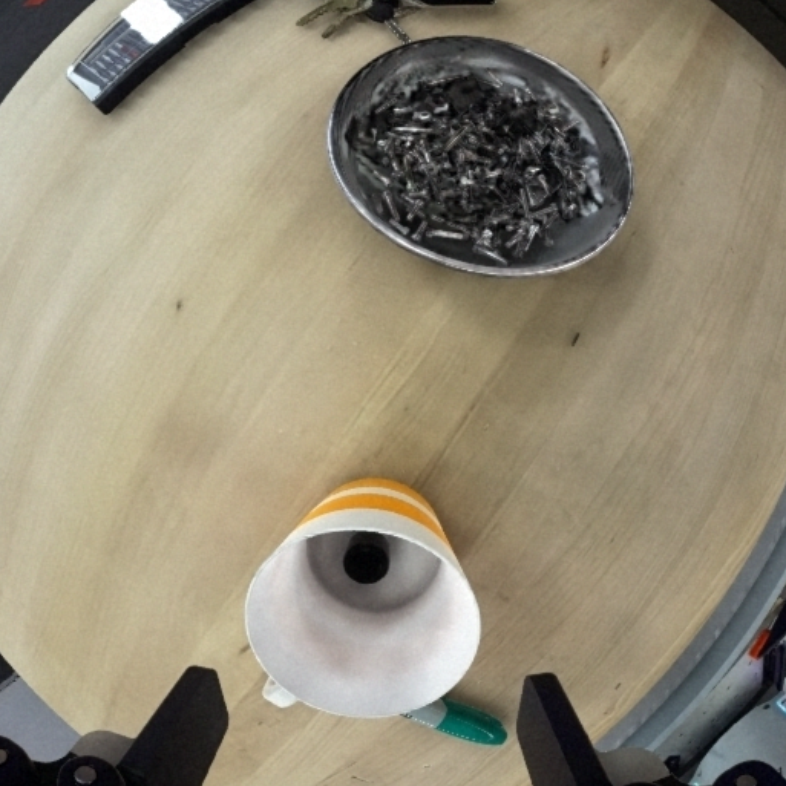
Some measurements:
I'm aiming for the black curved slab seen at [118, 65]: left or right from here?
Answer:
left
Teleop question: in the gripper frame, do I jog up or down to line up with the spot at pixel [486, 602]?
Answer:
down
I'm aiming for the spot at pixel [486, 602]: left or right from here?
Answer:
right
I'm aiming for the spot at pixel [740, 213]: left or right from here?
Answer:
right
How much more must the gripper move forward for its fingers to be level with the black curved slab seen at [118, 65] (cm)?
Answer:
8.5 centimetres
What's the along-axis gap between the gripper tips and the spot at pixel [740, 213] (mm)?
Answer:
104 millimetres
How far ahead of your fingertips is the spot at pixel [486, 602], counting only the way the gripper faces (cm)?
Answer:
10.6 centimetres
